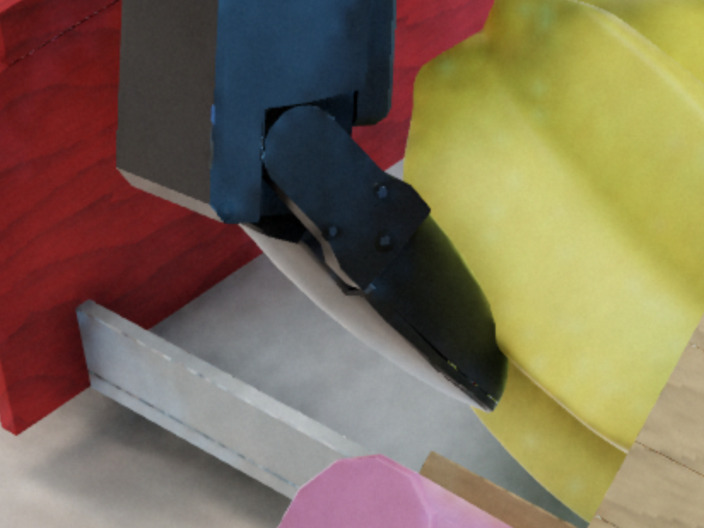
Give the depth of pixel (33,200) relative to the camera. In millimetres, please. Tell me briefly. Close to 541 mm.
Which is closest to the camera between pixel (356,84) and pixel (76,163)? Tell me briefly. The closer one is pixel (356,84).
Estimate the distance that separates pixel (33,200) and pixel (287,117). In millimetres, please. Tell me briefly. My estimate is 98 mm.
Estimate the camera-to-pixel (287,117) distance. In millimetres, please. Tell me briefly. 451 mm.
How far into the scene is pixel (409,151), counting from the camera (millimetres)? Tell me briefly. Depth: 496 mm.
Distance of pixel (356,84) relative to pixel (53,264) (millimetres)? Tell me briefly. Straight line: 106 mm.
